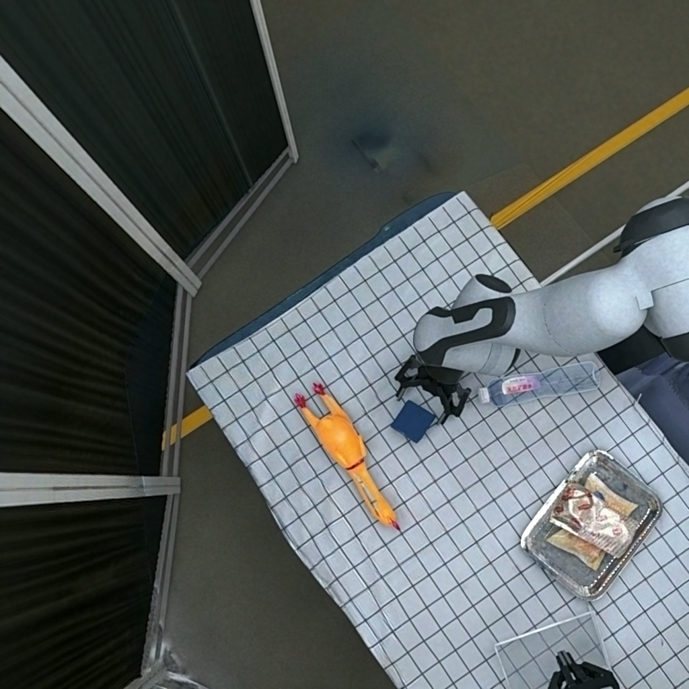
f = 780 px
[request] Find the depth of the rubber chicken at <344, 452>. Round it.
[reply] about 152 centimetres
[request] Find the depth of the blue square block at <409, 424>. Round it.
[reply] about 154 centimetres
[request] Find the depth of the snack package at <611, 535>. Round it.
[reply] about 148 centimetres
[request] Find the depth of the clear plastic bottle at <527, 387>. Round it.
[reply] about 153 centimetres
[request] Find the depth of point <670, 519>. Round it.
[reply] about 153 centimetres
